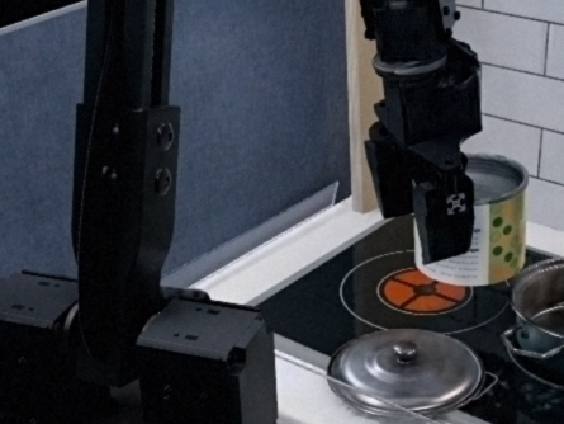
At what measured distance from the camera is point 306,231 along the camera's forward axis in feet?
2.83

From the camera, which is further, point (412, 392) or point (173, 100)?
point (173, 100)

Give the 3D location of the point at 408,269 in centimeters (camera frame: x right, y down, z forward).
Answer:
(8.4, 3.8, 79.5)

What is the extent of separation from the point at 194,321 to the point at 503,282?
1.432ft

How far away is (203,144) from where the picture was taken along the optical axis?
998mm

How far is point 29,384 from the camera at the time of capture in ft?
1.27

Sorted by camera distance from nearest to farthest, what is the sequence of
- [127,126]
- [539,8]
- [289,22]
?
[127,126] → [539,8] → [289,22]

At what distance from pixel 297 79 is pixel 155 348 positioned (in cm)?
73.2

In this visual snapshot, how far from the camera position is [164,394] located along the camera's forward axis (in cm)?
36.4

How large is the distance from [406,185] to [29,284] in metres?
0.35

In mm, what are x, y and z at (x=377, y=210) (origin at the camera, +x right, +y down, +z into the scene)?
(70, -1, 887)

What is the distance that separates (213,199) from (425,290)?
29.8cm

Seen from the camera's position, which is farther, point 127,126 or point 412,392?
point 412,392

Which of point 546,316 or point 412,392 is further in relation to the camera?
point 546,316

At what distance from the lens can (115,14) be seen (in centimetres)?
35.9

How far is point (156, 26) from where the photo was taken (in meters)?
0.37

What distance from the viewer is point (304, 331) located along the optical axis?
733 millimetres

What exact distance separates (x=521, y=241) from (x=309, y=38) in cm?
43.5

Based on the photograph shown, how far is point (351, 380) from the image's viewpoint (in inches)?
26.44

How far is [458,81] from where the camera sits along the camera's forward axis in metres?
0.65

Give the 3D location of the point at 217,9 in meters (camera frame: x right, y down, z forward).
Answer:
(-0.053, -0.165, 0.980)

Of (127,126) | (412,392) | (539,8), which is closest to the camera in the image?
(127,126)

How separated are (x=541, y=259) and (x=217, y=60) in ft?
1.10
